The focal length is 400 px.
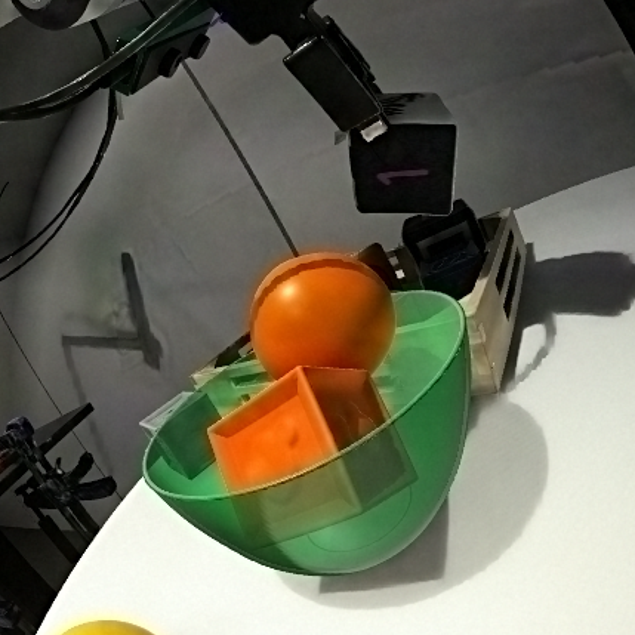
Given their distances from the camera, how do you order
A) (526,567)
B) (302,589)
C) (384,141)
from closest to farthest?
(526,567) < (302,589) < (384,141)

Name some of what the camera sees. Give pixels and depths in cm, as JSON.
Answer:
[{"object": "orange ball", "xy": [311, 295], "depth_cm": 17.4}]

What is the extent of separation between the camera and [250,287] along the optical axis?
1.01 metres

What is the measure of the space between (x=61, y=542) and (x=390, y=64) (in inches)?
42.53

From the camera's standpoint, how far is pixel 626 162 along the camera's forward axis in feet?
2.27

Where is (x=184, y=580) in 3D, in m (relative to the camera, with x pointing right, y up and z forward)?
(-0.070, -0.149, 0.185)

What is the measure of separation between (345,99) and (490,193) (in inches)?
27.95

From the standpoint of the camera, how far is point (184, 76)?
2.773ft

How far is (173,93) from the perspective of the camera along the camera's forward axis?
86.7cm

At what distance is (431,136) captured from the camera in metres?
0.25

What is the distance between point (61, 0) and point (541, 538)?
1.297 ft

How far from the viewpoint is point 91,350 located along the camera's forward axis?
1.24 m

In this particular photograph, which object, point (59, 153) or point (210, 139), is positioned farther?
point (59, 153)

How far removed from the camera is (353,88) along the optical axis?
8.07 inches

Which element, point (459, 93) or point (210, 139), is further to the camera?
point (210, 139)

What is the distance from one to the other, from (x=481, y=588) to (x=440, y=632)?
2.3cm

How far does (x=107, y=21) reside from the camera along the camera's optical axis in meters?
0.81

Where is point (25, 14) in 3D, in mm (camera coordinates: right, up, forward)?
(-197, 231, 180)
